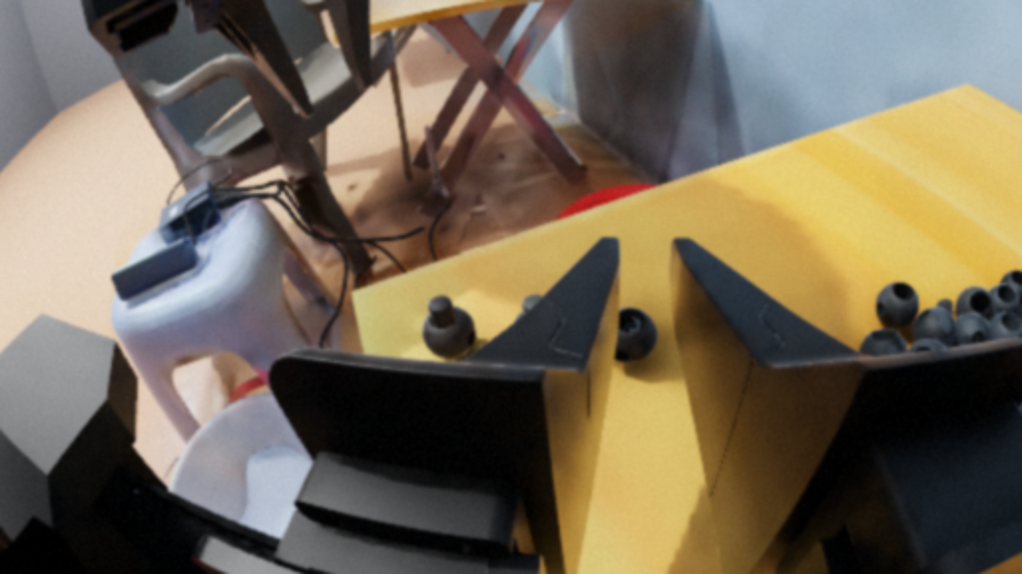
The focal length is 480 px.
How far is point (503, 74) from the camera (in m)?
0.88
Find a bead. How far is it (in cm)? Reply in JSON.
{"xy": [901, 309], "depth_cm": 14.2}
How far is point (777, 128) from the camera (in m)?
0.70
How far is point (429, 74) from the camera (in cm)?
177.4
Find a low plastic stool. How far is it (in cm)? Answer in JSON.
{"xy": [238, 305], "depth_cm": 46.6}
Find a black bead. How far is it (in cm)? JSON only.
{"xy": [435, 341], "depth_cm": 14.0}
